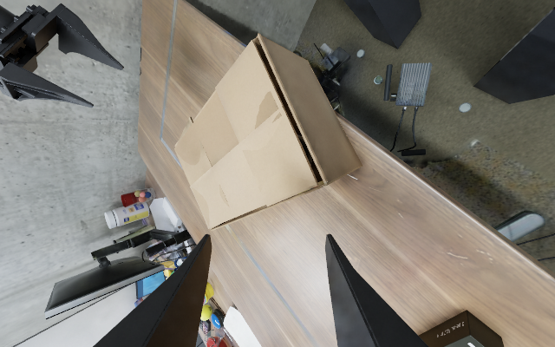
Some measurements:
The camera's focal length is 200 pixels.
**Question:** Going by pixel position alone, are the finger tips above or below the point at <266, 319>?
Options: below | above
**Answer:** above

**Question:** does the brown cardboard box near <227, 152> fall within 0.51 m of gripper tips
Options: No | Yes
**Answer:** Yes

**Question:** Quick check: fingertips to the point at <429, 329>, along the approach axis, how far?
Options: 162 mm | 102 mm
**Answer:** 102 mm

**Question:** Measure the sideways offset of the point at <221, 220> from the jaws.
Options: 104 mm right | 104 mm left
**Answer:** 104 mm left

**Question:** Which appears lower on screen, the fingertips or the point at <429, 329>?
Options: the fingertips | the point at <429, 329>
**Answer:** the point at <429, 329>

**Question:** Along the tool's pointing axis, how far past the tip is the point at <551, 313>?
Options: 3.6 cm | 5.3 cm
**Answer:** 5.3 cm

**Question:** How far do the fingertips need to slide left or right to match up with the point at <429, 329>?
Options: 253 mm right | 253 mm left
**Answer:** 253 mm right

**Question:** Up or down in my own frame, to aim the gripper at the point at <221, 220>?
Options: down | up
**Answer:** down

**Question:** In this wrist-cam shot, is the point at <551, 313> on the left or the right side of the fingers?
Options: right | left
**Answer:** right

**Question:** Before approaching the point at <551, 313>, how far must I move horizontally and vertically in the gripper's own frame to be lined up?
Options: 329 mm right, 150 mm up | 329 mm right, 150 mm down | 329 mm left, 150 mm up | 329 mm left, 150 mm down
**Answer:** 329 mm right, 150 mm down

